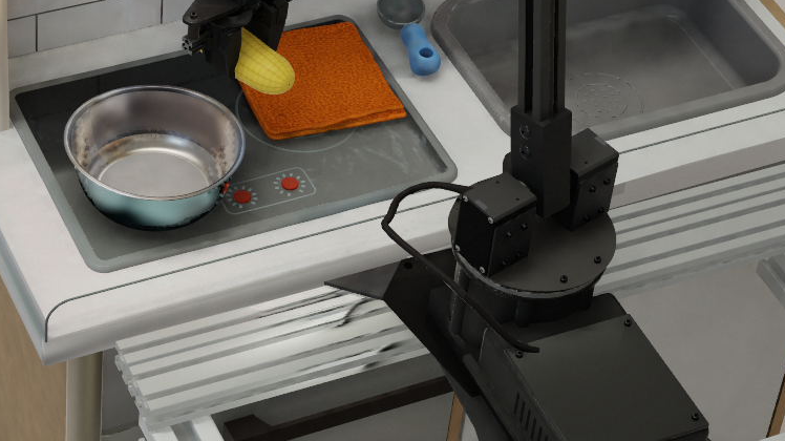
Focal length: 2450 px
> What depth does the camera see the silver metal pot at? Roughly is fine.
The silver metal pot lies at roughly 6 feet from the camera.
> Does the silver metal pot fit in 0.2 feet of space side to side?
No.
